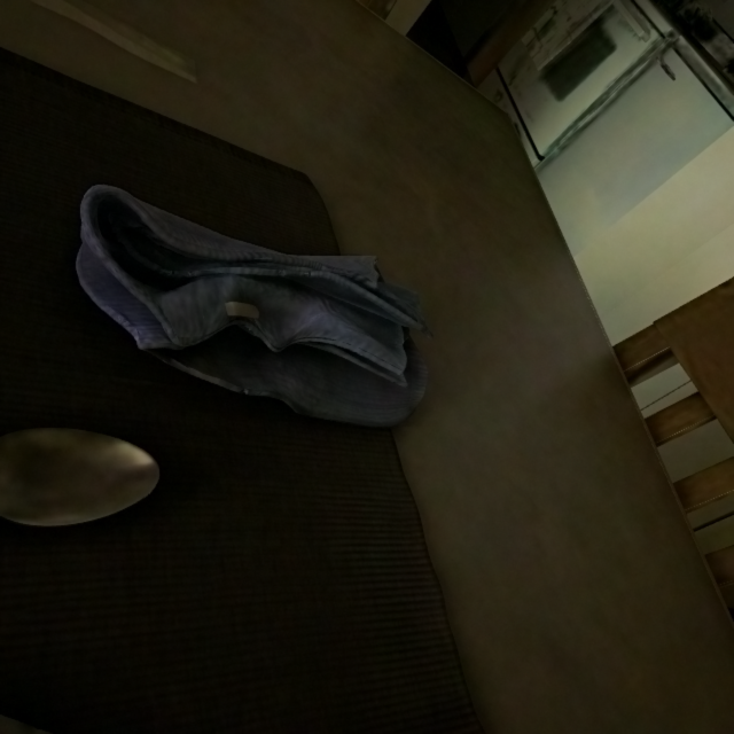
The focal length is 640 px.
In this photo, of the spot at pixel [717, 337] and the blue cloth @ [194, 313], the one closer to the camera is the blue cloth @ [194, 313].
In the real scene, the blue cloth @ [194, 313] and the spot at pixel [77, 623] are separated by 9.9 centimetres, point to point.
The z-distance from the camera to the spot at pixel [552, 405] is 44.0 centimetres.
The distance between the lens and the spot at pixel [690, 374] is 55.2 centimetres.
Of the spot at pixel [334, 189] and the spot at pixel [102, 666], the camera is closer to the spot at pixel [102, 666].
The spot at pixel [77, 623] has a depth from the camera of 18.2 centimetres.
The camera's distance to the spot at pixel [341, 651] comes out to 22.9 centimetres.
